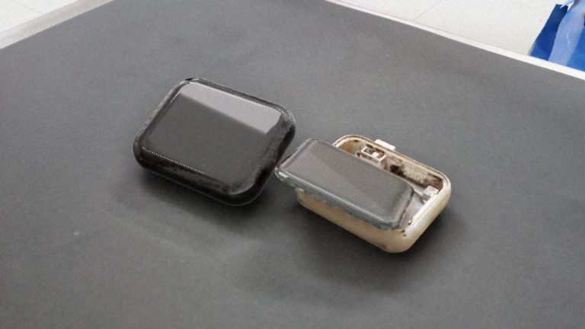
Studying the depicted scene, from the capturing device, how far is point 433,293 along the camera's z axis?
15.9 centimetres

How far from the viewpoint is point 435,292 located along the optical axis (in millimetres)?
159

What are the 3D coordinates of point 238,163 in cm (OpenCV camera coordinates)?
(-1.6, 0.0, 17.6)

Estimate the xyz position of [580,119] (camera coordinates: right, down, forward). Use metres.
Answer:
(0.108, -0.017, 0.226)

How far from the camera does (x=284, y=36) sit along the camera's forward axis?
0.884 ft

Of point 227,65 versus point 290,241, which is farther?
point 227,65

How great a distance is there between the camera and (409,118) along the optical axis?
0.222 m

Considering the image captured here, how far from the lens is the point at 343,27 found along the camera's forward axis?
279 millimetres

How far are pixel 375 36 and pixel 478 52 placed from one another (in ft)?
0.150

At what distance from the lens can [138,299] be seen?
0.502ft

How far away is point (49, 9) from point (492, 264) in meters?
1.708

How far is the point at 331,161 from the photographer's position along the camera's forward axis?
176 millimetres

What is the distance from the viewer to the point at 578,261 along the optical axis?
0.556ft

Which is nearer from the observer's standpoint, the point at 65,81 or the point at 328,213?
the point at 328,213

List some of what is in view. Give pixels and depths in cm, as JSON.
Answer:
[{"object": "dark grey watch screen", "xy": [344, 184], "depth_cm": 16.8}, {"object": "black smartwatch", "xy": [230, 148], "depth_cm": 17.9}]

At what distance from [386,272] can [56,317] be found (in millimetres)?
86

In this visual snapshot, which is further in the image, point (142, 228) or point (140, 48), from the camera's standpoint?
point (140, 48)

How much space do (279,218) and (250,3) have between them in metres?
0.152
